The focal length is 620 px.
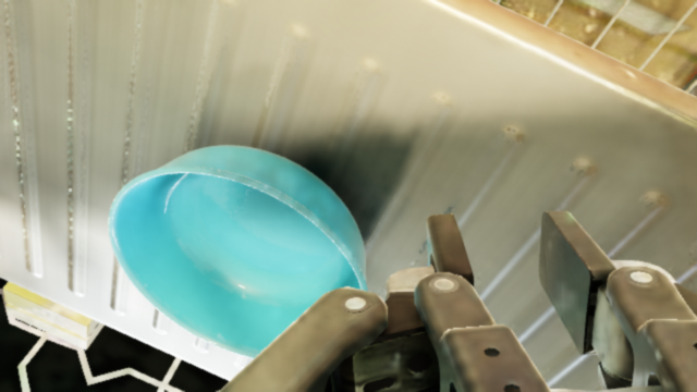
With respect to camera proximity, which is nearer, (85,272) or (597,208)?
(597,208)

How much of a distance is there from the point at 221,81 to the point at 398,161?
77 mm

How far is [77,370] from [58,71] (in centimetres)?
33.1

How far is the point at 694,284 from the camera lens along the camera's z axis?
0.24m

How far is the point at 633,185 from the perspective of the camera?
0.732 feet

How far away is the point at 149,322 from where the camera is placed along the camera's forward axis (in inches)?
15.18

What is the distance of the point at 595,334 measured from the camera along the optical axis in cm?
13.5

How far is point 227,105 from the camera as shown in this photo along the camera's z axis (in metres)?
0.25

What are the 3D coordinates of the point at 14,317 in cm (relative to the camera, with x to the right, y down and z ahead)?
(-28.4, 10.3, 52.4)

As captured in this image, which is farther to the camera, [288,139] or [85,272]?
[85,272]

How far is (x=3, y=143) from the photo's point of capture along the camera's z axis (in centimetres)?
31.1

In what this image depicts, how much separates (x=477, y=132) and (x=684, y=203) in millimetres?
78

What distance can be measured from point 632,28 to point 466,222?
20.1 cm

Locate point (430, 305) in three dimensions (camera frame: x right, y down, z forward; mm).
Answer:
(16, 21, 118)

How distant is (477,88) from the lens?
0.22 m

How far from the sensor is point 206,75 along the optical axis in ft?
0.80

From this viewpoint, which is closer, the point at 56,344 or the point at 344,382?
the point at 344,382
